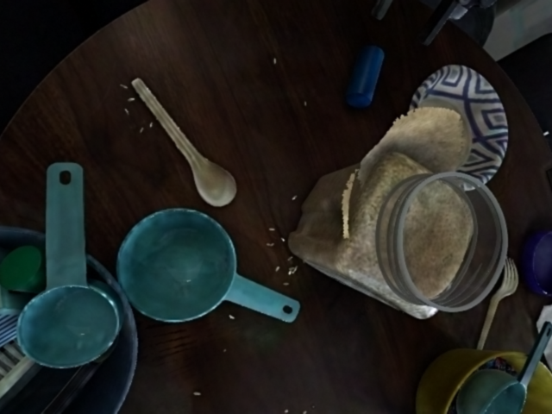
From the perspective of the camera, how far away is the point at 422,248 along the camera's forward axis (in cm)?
19.0

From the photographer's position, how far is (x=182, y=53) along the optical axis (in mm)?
271

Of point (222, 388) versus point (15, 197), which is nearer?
point (15, 197)

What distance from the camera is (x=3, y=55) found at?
1117 millimetres

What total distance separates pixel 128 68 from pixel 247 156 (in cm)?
14.0

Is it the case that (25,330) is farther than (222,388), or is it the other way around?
(222,388)

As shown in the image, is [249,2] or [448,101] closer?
[249,2]

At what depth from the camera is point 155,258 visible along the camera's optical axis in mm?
255

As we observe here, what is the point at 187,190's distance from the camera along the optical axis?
26.9 centimetres

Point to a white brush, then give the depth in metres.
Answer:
[9,374], 0.194 metres

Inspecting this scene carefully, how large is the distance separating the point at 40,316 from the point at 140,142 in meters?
0.16

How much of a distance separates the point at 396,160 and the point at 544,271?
39.8cm

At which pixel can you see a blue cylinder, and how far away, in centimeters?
(365, 60), 29.7 centimeters

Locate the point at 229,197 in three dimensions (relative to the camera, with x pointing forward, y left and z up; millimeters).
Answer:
(278, 48, 10)

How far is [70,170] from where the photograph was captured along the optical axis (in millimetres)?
185

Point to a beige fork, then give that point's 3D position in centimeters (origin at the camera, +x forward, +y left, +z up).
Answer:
(506, 281), at (36.2, -31.3, -10.1)

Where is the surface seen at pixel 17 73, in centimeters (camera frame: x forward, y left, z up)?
(112.8, 109.5, 56.5)

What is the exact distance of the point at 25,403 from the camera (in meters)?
0.22

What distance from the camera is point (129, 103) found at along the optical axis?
0.843ft

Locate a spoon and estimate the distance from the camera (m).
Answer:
[221,191], 0.276 m

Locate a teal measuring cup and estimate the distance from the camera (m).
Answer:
[168, 273], 0.259 m

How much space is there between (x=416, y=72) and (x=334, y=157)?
0.547ft
